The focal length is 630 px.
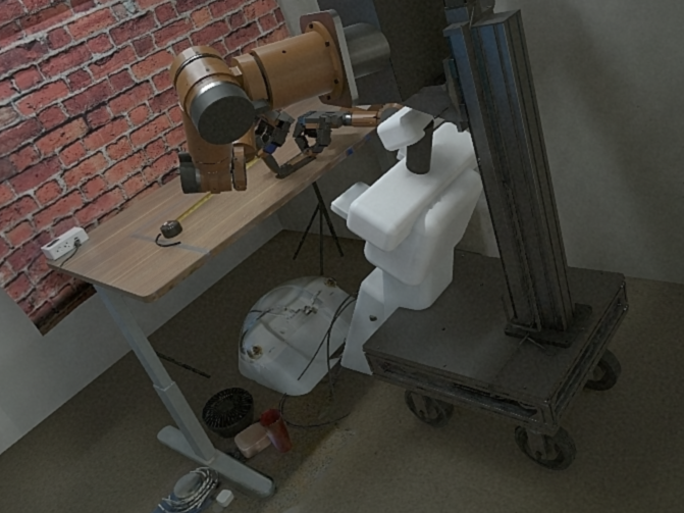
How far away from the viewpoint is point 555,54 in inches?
83.72

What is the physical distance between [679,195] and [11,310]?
2720mm

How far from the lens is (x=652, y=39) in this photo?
6.249 feet

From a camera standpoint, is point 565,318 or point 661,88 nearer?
point 565,318

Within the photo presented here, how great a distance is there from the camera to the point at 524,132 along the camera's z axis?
4.635 ft

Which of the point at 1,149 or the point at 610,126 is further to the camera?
the point at 610,126

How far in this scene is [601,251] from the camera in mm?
2452

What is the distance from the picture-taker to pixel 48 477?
2.54 m

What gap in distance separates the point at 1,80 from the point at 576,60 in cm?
188.0

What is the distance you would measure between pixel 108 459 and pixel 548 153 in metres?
2.11

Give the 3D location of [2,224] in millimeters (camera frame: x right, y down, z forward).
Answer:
(-1118, -104, 2036)

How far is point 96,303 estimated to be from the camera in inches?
119.76

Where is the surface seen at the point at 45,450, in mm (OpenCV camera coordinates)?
(-1293, 844, 2710)

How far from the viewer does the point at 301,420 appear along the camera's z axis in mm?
2345

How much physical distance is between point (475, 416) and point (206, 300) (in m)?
1.79

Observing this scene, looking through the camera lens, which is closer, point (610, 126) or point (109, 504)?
point (610, 126)

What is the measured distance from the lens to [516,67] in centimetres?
136.2
